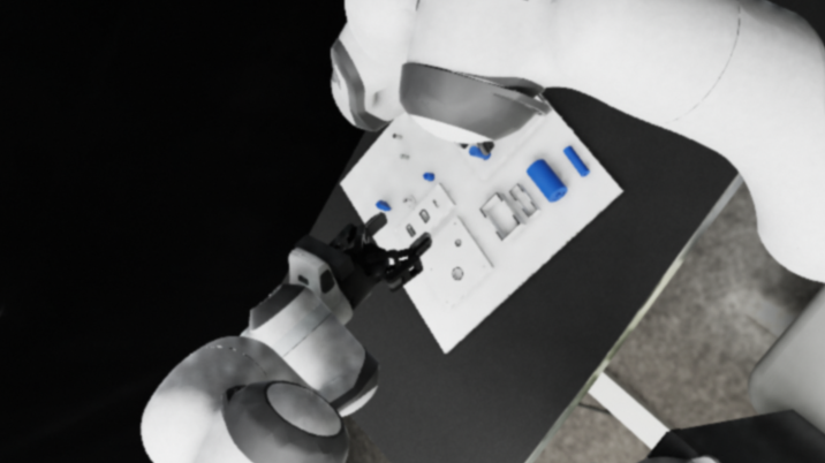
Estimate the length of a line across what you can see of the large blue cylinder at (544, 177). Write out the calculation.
Real size: about 6.5 cm
Endpoints: (533, 163), (561, 198)
Size in the image = sqrt((561 - 533)^2 + (198 - 163)^2) = 45 px
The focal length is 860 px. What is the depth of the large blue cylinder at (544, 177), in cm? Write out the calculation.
Distance from the camera = focal length * real size / size in the image = 860 * 6.5 / 45 = 124.2 cm
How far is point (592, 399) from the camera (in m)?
2.02
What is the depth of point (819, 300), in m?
1.51
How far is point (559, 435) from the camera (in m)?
2.07
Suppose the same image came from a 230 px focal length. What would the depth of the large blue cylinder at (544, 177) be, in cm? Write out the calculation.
Distance from the camera = focal length * real size / size in the image = 230 * 6.5 / 45 = 33.2 cm
